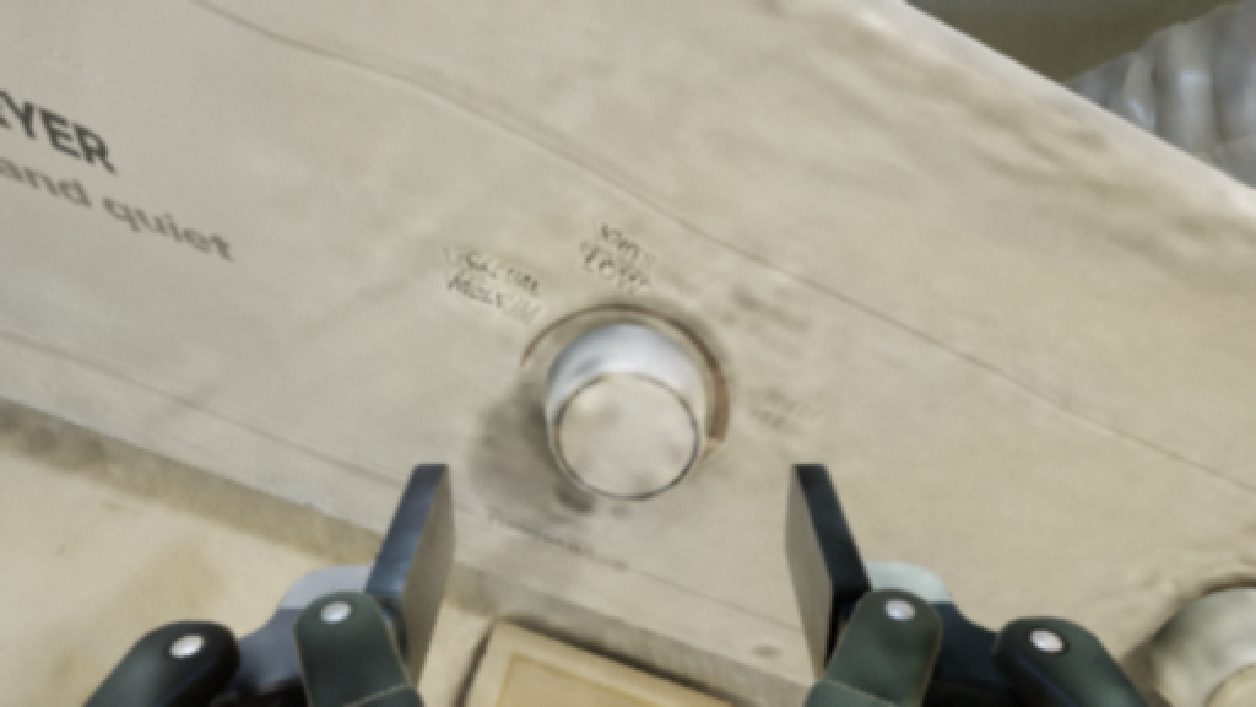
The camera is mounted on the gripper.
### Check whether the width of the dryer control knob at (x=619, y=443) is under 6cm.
Yep.

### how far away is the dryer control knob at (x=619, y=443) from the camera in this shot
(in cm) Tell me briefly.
From the viewpoint of this photo, the dryer control knob at (x=619, y=443) is 19.0cm away.

